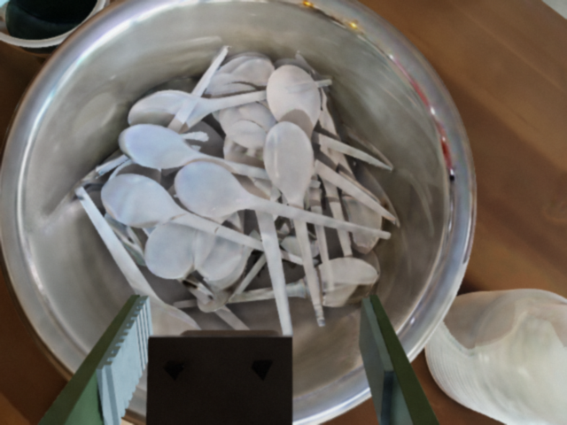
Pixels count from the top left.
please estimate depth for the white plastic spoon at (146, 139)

The depth of the white plastic spoon at (146, 139) is 0.364 metres.

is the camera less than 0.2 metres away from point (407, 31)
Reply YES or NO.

NO

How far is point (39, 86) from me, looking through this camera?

The camera sees point (39, 86) at a depth of 0.302 metres.

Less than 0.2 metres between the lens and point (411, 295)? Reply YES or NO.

NO

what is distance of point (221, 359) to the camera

The z-distance from the camera to point (221, 359) is 0.087 metres.

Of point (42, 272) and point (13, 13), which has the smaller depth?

Between point (42, 272) and point (13, 13), the lens is nearest to point (42, 272).

